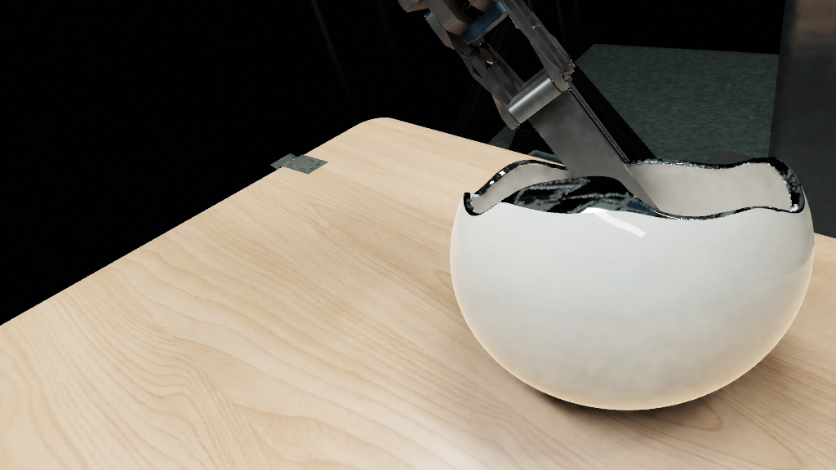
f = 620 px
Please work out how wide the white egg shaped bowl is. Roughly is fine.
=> Around 12 centimetres, I'd say.
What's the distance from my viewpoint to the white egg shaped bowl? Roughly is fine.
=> Approximately 20 centimetres.
